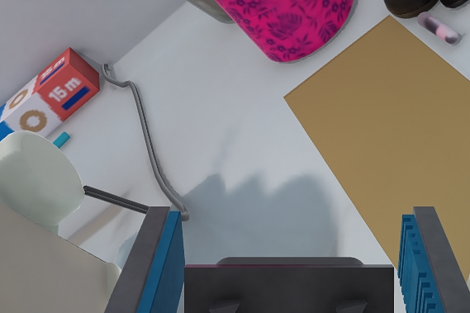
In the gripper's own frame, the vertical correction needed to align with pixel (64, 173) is 78 mm down.
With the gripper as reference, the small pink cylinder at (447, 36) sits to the right.
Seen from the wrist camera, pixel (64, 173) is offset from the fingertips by 136 mm to the left.
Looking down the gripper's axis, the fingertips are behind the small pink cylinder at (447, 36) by 277 mm.
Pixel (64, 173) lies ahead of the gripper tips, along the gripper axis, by 200 mm.
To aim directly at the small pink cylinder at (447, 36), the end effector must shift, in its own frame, down.
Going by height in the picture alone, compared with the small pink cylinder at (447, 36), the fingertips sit lower.
